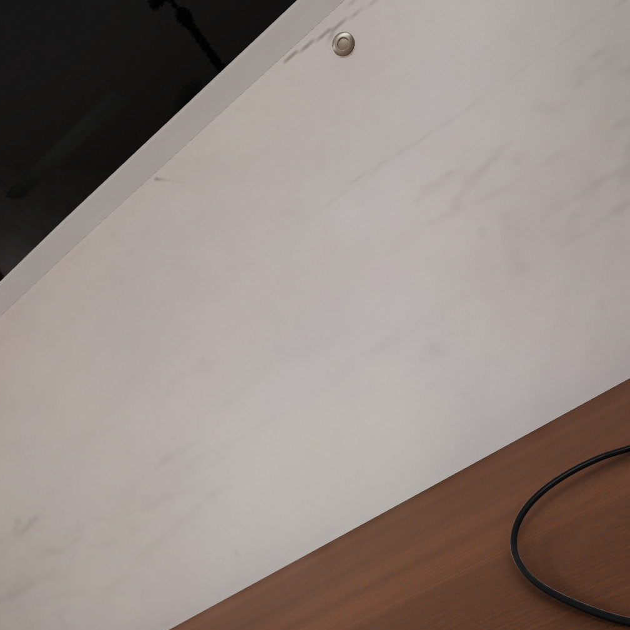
The distance from the camera to the point at (430, 75) is 456 millimetres.
From the black charging cable located at (612, 617) to the point at (512, 87) it is 346 millimetres.
The camera is separated from the black charging cable located at (612, 617) by 262 millimetres.
By my estimate, the point at (145, 223) is 524 millimetres from the camera.
The estimated depth of the point at (281, 539) from the camera is 554 millimetres.
From the viewpoint of this photo, the point at (567, 445) is 432 millimetres away.
Relative to the camera, the point at (512, 87) sits at a depth of 446 millimetres.
The distance between the lens and the point at (460, 277) is 478 millimetres.
